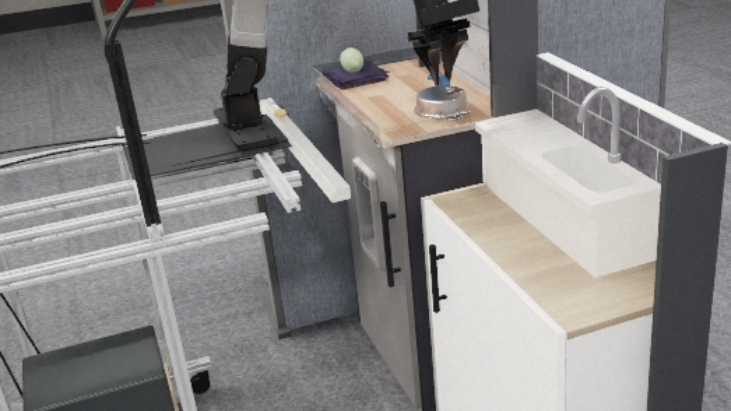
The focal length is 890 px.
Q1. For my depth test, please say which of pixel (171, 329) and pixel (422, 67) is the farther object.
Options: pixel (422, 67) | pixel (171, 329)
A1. pixel (422, 67)

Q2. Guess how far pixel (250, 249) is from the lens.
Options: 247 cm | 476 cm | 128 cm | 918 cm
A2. 247 cm

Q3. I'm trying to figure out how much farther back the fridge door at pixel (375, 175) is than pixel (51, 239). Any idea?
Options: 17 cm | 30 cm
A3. 30 cm

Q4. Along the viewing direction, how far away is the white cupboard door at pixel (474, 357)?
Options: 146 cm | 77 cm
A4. 146 cm

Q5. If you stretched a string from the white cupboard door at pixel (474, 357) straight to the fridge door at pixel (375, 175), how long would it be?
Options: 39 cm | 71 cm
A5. 39 cm

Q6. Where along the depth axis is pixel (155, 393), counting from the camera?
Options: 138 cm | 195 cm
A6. 138 cm

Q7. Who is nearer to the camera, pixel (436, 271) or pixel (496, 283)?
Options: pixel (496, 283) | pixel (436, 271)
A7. pixel (496, 283)

